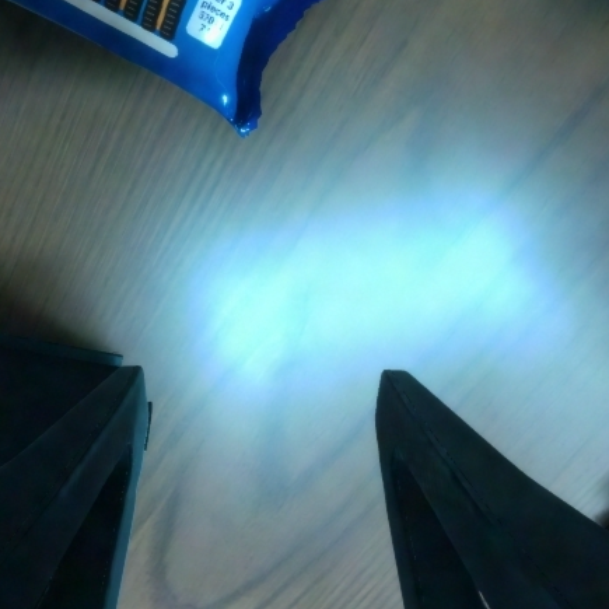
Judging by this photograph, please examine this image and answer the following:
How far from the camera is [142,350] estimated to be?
0.662 ft

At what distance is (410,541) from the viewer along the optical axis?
0.087 meters

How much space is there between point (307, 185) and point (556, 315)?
12.1 cm

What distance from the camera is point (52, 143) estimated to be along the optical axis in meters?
0.153

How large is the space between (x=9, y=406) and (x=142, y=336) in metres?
0.053

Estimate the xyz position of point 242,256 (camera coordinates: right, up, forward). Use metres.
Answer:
(-0.025, 0.020, 0.188)

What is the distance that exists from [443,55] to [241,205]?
8.5cm

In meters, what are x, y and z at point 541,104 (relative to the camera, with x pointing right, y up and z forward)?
(0.081, 0.072, 0.178)

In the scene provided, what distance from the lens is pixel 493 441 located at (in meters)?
0.259

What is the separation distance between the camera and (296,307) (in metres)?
0.204

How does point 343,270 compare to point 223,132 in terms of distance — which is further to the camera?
point 343,270

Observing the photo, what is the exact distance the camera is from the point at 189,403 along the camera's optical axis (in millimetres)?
219

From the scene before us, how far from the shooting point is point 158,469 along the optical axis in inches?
9.27

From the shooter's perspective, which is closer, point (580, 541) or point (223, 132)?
point (580, 541)

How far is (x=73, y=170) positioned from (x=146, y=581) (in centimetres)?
21.6

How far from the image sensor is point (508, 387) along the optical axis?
243 mm

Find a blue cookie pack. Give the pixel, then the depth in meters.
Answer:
(171, 6), 0.105 meters
